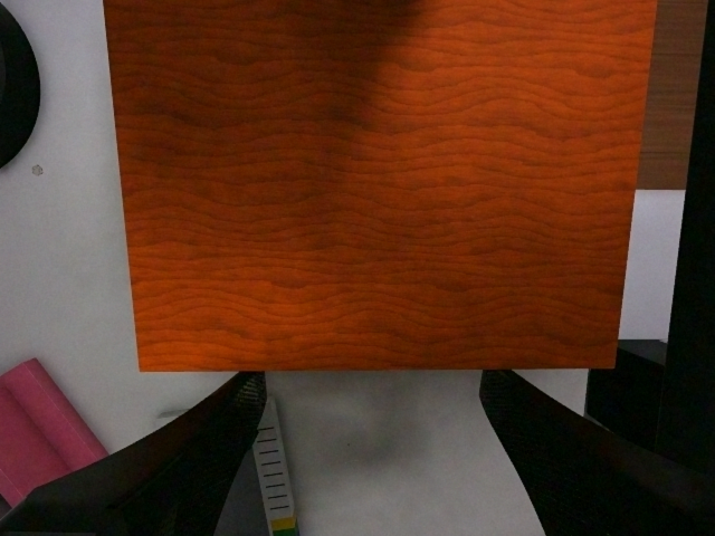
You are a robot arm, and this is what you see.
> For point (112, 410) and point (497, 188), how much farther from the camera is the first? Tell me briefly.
The camera's distance to point (112, 410) is greater than its distance to point (497, 188) by 95 millimetres.
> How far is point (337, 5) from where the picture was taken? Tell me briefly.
Looking through the camera, point (337, 5) is about 91 millimetres away.
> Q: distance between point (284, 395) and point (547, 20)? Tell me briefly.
The straight-line distance between point (284, 395) and point (547, 20) is 243 millimetres.
